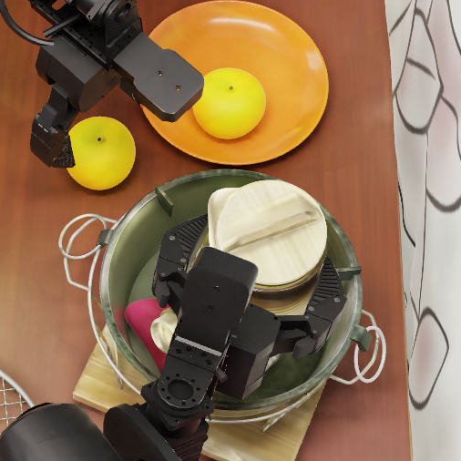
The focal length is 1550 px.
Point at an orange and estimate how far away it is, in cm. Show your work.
Location: (99, 170)
Edge pixels: (99, 190), (103, 116)
Size in pixels = sqrt((103 - 99)^2 + (190 - 116)^2) = 74 px
True size ≈ 7.4 cm
Depth = focal length * true size / size in pixels = 1550 * 7.4 / 74 = 155.0 cm
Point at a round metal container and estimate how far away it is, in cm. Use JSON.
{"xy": [119, 271], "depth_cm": 138.9}
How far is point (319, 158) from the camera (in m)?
1.603
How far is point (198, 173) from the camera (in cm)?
140.6
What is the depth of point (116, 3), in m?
1.257
